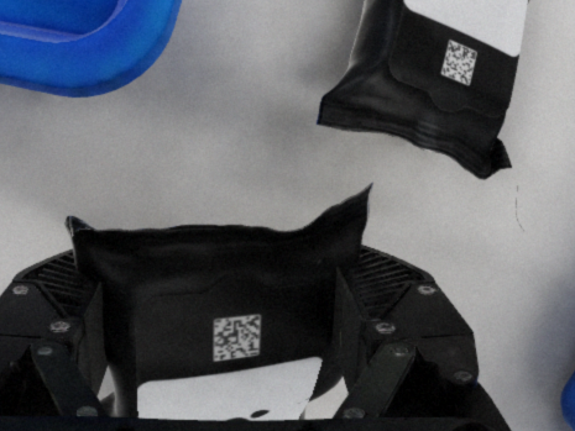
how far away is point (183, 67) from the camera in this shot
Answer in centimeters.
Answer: Depth: 22.3 centimeters.
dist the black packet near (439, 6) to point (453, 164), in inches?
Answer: Around 2.8 inches.
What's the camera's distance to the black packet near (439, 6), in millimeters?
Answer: Estimated at 195 millimeters.
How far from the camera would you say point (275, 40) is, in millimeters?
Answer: Depth: 227 millimeters.
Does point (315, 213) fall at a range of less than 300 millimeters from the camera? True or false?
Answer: True
